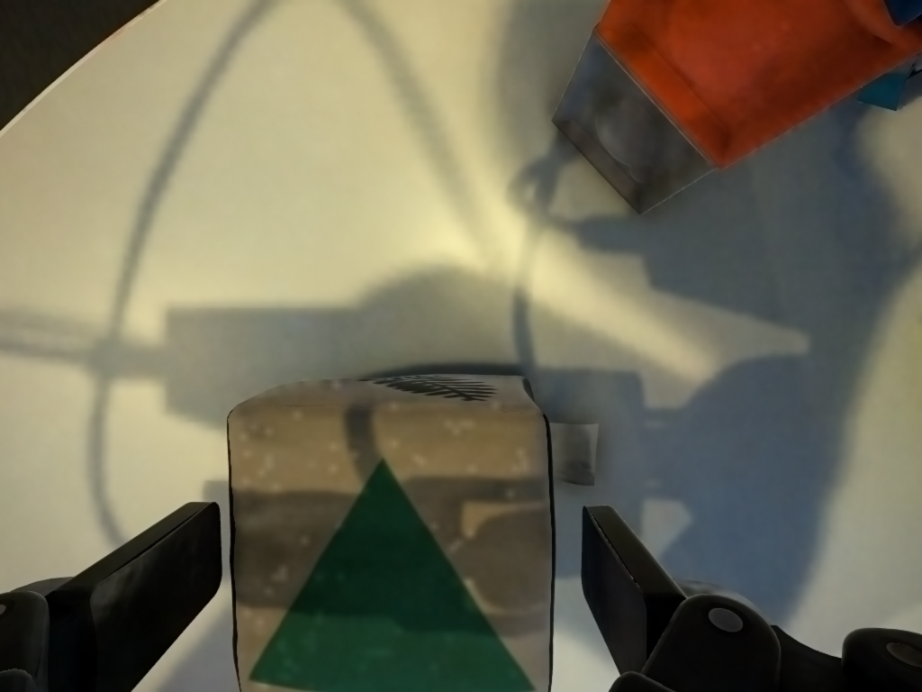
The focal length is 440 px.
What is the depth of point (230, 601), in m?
0.184
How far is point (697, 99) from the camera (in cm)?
11.7
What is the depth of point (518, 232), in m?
0.179
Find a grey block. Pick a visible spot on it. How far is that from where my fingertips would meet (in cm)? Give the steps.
Where the fingertips would meet: at (407, 515), depth ~ 11.8 cm
Grey block: at (611, 109), depth ~ 14.6 cm
Ahead = object depth - fingertip depth = 14.6 - 11.8 = 2.8 cm
Right of the fingertips ~ 6.5 cm
Down from the fingertips ~ -12.4 cm
Straight-line distance = sqrt(ahead**2 + right**2 + down**2) = sqrt(2.8**2 + 6.5**2 + (-12.4)**2) = 14.3 cm
